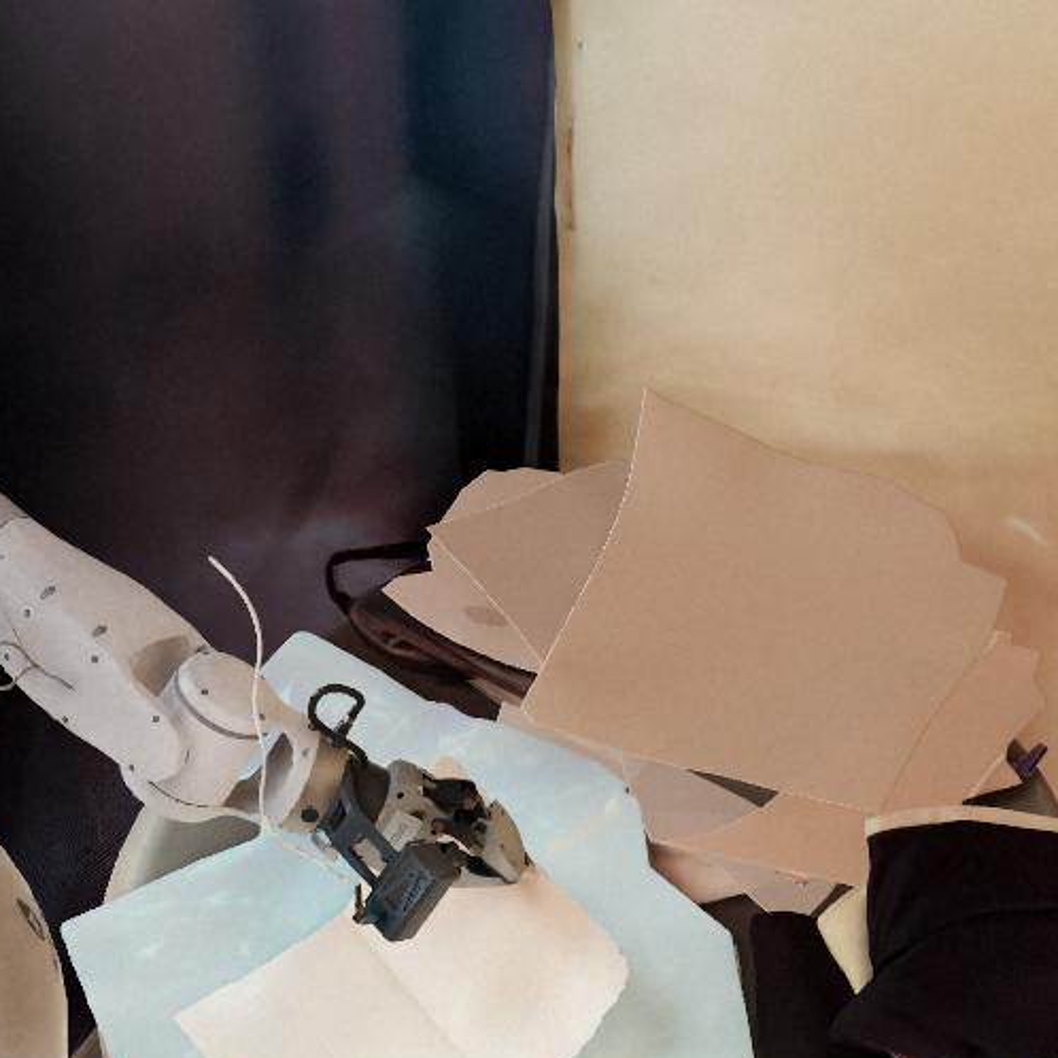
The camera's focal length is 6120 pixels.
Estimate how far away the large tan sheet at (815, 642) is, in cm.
462.7
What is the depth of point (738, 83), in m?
4.331
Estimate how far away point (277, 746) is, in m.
4.207
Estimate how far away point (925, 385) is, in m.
4.571
